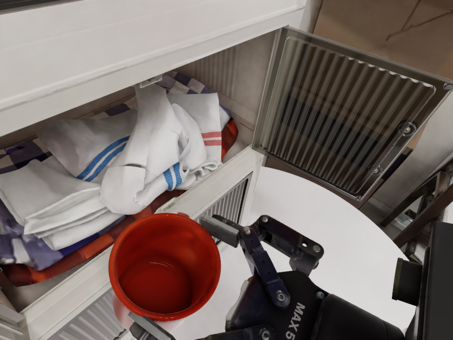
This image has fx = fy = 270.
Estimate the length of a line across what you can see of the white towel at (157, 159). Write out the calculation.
Real size ≈ 16.2 cm
Opposite edges: (138, 212), (177, 104)
Size in the image = √((177 − 138)² + (212 − 104)²) = 115 px
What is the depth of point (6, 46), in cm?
13.5
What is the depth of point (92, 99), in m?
0.186
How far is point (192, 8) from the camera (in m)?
0.205
